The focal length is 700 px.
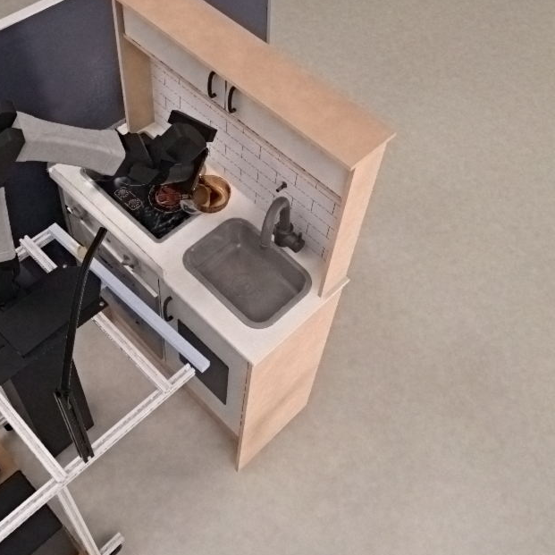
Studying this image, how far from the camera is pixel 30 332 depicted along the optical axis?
130.2cm

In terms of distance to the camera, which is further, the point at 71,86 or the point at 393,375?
the point at 393,375

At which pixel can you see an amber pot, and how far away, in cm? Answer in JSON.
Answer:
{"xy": [214, 189], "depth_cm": 145.0}

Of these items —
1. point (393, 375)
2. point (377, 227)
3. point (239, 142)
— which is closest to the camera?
point (239, 142)

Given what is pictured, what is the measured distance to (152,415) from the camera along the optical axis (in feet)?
6.465

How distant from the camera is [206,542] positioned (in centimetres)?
181.0

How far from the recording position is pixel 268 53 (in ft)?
3.843

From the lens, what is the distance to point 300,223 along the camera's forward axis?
1457 millimetres

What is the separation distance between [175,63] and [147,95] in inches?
10.94

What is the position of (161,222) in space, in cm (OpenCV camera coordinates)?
(-25.0, -11.8, 148.5)

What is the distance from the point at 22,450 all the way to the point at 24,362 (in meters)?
0.709

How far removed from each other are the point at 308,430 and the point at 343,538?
0.949 feet

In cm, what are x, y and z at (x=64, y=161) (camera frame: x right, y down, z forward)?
(-34.4, -18.8, 110.1)

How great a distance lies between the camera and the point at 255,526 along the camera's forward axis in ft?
6.040

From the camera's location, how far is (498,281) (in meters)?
2.322

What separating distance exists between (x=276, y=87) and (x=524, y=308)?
145.0cm

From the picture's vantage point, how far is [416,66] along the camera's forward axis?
2878mm
